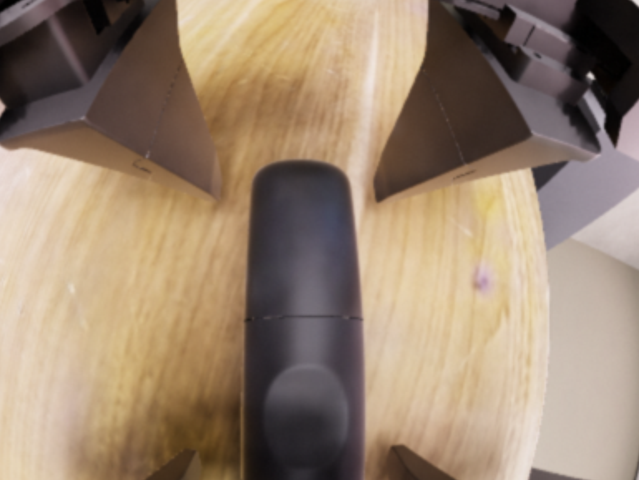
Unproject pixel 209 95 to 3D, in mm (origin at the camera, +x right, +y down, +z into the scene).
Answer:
(-61, -84, 155)

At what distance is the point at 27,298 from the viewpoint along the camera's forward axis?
0.096 m

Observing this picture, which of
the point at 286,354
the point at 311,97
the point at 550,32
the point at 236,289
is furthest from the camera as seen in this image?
the point at 311,97

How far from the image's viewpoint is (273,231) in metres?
0.103

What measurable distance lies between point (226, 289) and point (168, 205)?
0.048 metres

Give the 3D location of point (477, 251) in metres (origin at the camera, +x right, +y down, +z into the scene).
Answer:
(0.074, 0.005, 0.131)

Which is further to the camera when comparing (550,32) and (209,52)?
(209,52)

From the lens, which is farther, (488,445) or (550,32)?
(488,445)

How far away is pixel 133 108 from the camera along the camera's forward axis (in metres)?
0.048

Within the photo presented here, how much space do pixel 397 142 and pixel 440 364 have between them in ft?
0.277

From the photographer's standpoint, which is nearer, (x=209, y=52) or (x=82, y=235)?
(x=82, y=235)

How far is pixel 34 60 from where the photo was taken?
0.028 meters

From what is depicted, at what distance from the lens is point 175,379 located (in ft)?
0.314

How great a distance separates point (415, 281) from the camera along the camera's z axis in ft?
0.400

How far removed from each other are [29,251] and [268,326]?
13.4 centimetres

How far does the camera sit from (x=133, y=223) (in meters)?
0.119

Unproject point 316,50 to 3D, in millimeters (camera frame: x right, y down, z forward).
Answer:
(1, -129, 182)

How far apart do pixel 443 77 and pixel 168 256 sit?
11.6cm

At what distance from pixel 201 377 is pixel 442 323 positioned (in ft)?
0.314

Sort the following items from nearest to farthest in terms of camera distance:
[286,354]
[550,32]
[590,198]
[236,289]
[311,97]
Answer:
[550,32]
[286,354]
[236,289]
[311,97]
[590,198]

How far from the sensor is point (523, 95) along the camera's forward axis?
4.8 centimetres

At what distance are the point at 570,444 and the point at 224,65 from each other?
169.5cm

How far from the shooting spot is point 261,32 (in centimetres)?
18.9
